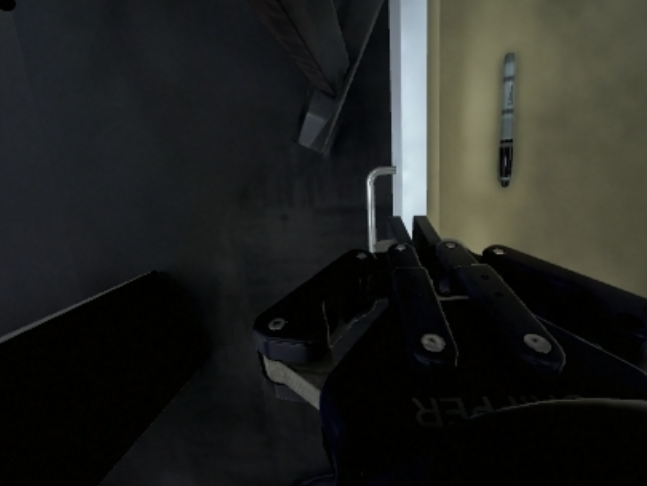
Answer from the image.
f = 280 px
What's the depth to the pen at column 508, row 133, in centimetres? 26.5 cm
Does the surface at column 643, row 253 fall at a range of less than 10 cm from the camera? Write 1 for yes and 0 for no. 0
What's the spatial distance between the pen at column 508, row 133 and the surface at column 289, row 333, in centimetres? 30.9 cm
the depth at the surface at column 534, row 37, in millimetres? 246 mm
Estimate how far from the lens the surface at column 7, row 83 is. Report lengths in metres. 1.016 m
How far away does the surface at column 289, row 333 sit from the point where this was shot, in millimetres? 84 mm
